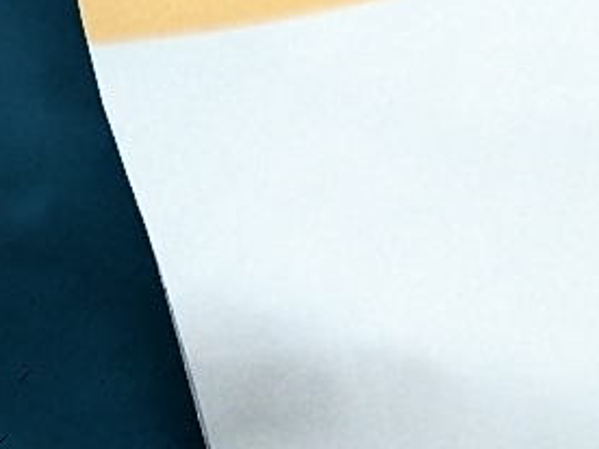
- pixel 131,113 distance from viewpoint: 13.6 cm.
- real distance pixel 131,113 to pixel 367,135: 3.2 cm.
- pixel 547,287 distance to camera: 16.5 cm.
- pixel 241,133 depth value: 14.1 cm.
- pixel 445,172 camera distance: 15.1 cm.
